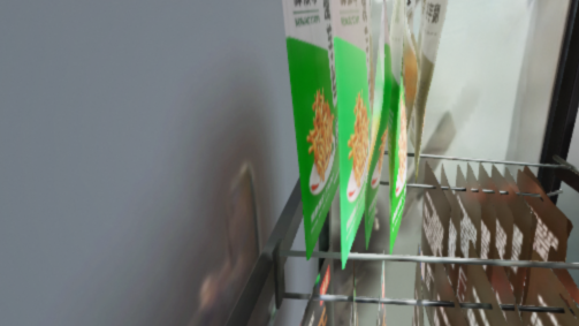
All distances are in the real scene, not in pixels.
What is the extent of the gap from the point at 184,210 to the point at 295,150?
283 mm

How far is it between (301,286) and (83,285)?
463 mm

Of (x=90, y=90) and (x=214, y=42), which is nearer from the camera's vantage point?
(x=90, y=90)

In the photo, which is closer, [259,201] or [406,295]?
[259,201]

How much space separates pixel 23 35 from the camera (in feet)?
0.404

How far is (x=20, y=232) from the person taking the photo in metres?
0.128

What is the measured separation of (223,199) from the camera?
0.908 feet

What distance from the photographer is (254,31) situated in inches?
12.55

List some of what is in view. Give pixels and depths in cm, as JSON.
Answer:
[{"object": "green snack packet", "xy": [397, 141], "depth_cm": 30.6}]

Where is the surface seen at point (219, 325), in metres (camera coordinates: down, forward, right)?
(0.113, 0.283, -0.047)

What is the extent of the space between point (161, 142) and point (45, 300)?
0.267 ft

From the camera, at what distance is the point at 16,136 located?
0.407 ft

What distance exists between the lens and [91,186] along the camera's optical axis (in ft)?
0.506

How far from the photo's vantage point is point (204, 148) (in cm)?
24.2

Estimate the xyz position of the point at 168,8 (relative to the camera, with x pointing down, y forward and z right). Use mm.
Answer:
(-76, 194, -58)

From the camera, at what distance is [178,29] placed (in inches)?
8.07

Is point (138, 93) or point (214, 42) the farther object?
point (214, 42)

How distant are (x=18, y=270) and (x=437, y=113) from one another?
622 millimetres
